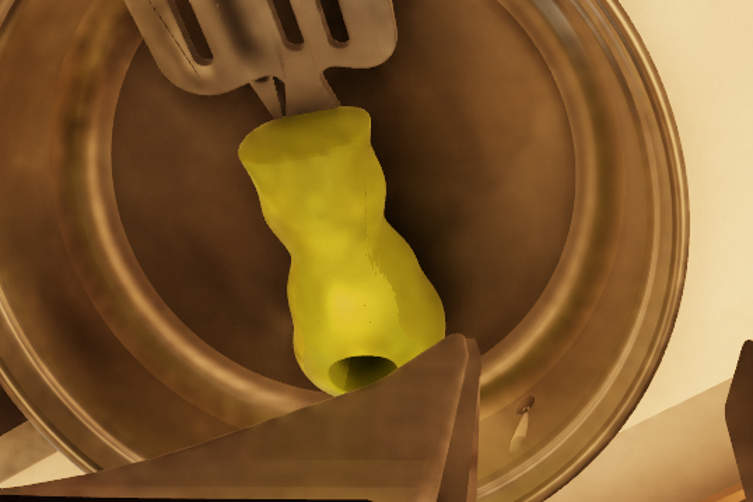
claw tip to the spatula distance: 4.8 centimeters
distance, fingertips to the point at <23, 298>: 9.0 centimeters
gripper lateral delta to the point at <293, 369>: left by 4.2 centimeters
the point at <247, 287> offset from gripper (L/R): left by 4.9 centimeters
